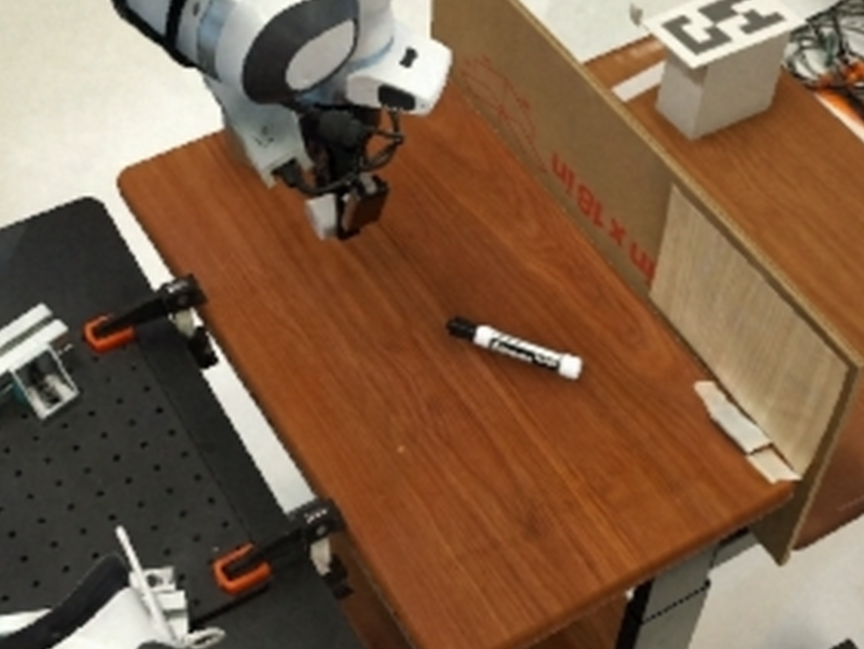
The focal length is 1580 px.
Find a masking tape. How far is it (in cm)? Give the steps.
Position in the image: (736, 419)
Opposite edges: (702, 381), (783, 479)
Span in pixels = √((783 - 702)² + (479 - 381)²) = 127 px
True span ≈ 10.7 cm
Distance from the camera = focal length × true span / span in pixels = 1580 × 10.7 / 127 = 133.1 cm
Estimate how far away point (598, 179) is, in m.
1.417
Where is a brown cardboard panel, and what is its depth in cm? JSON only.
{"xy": [800, 379], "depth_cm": 124.8}
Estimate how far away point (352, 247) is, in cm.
145.1
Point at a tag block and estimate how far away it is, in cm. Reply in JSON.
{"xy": [717, 53], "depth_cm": 163.2}
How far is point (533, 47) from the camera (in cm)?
142.0
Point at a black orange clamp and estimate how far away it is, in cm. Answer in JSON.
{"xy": [309, 521], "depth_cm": 123.7}
